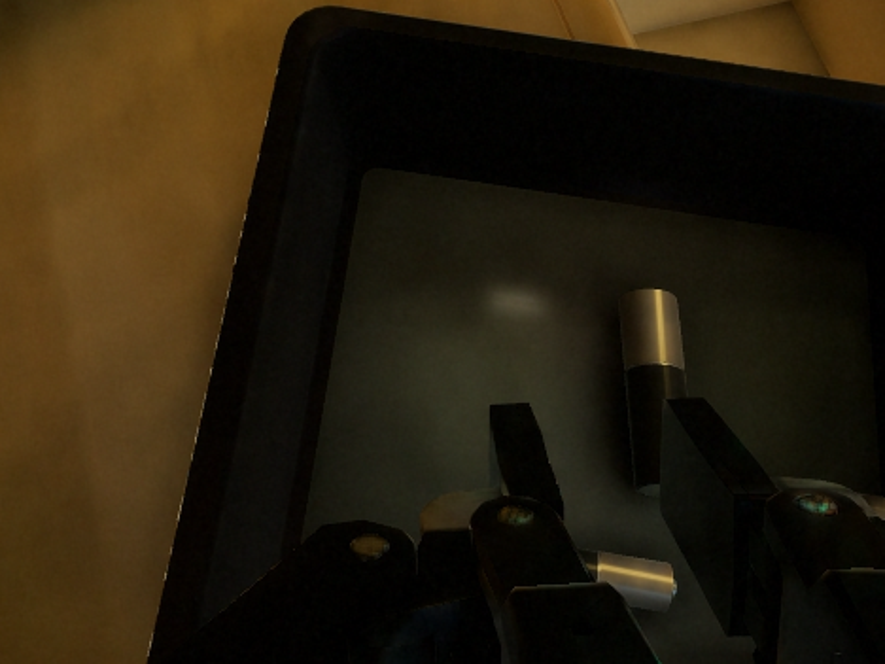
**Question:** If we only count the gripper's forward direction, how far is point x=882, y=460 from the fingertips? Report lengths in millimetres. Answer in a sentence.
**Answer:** The approach depth from the fingertips to point x=882, y=460 is about 67 millimetres.

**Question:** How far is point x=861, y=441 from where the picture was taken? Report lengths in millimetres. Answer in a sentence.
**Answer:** The camera sees point x=861, y=441 at a depth of 247 millimetres.

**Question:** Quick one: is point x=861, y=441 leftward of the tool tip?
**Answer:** No

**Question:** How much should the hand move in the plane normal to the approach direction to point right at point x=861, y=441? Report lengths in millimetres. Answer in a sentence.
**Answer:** The in-plane displacement from the gripper axis to point x=861, y=441 amounts to 80 millimetres to the right and 29 millimetres down.

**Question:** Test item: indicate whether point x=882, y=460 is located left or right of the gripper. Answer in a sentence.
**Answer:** For alignment with point x=882, y=460, the direction of travel is right.

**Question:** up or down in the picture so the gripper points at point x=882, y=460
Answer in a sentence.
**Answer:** Pointing the TCP at point x=882, y=460 means moving it in the image down.

